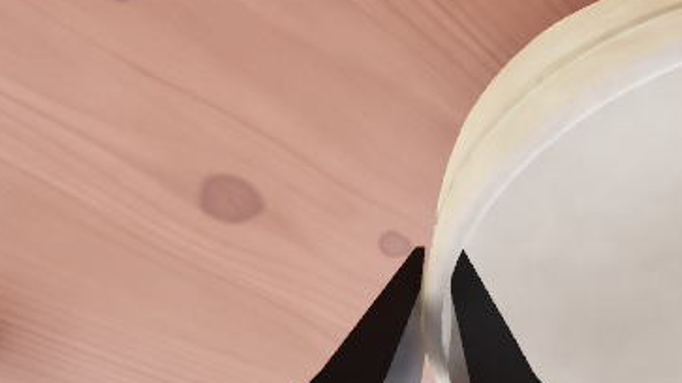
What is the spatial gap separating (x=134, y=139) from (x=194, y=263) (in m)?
0.047

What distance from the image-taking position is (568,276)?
167 mm

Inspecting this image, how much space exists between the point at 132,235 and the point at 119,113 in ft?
0.139

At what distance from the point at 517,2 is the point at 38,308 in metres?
0.178

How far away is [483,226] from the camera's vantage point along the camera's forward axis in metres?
0.154

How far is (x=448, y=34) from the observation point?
159mm

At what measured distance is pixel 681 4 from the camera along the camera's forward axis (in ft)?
0.284

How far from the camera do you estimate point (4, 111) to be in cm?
17.9

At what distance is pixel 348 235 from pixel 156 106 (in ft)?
0.220

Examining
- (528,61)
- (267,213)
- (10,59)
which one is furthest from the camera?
(267,213)

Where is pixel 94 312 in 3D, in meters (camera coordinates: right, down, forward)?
(-0.077, 0.039, 0.224)

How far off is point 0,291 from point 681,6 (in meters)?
0.211

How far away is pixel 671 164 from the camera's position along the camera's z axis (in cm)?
15.3

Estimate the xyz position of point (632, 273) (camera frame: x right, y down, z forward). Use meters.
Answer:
(0.084, 0.024, 0.166)

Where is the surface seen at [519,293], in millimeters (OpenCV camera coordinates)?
(48, 27, 160)

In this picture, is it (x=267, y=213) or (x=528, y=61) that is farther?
(x=267, y=213)

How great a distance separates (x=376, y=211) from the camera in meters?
0.195

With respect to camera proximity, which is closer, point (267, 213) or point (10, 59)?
point (10, 59)

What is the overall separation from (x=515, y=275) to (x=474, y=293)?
0.061 m

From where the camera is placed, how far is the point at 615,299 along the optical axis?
165 millimetres

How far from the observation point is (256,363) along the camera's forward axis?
239mm

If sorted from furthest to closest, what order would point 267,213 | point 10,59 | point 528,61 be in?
point 267,213, point 10,59, point 528,61
